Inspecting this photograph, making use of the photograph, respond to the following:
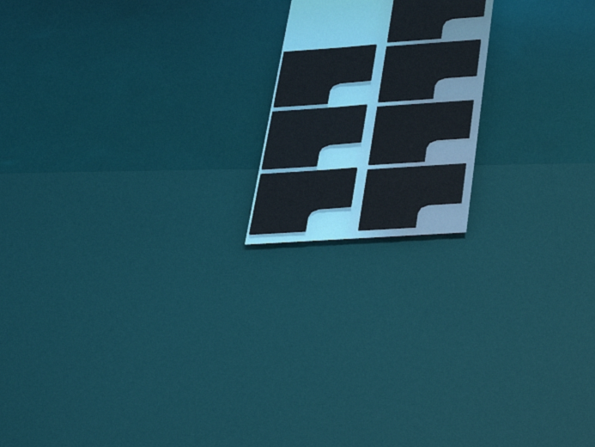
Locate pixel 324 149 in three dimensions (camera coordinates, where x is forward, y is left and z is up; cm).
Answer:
(73.9, -0.7, 2.1)

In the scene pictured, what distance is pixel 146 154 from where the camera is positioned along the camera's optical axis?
2.481 feet

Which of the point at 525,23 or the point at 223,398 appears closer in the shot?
the point at 223,398

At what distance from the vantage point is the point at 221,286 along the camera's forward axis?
71.4 cm

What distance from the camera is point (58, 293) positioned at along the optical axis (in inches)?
28.57

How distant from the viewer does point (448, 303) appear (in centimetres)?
69.2

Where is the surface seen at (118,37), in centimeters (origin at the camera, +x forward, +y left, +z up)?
(79.4, 5.4, 5.6)

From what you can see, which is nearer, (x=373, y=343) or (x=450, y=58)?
(x=373, y=343)

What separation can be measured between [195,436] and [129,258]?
0.229 feet

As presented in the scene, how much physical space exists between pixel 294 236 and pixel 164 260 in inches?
1.45

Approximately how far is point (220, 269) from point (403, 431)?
8.2cm

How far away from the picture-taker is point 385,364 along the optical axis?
68.2 cm

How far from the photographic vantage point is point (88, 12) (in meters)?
0.805

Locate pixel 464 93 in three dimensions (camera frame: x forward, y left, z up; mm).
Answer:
(742, -46, 36)

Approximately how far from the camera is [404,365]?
0.680 m

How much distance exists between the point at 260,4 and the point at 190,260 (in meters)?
0.102

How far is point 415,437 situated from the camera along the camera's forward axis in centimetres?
66.3

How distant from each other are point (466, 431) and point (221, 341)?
7.6 cm

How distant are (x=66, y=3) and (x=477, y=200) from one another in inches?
6.47

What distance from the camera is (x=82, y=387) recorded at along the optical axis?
700 millimetres
